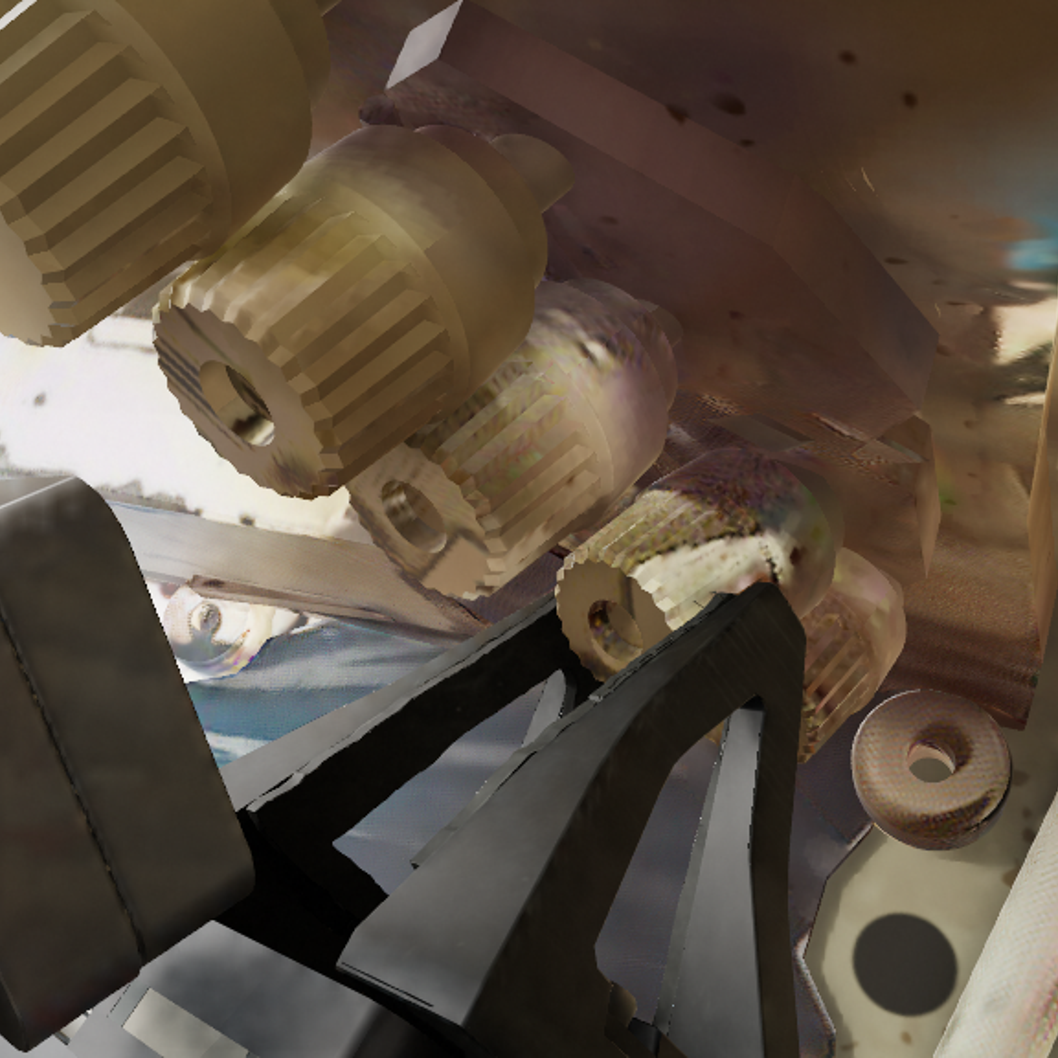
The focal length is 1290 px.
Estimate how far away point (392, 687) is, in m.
0.18
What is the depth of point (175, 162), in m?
0.10
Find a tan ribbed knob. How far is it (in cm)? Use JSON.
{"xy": [315, 307], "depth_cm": 11.8}
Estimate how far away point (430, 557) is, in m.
0.15
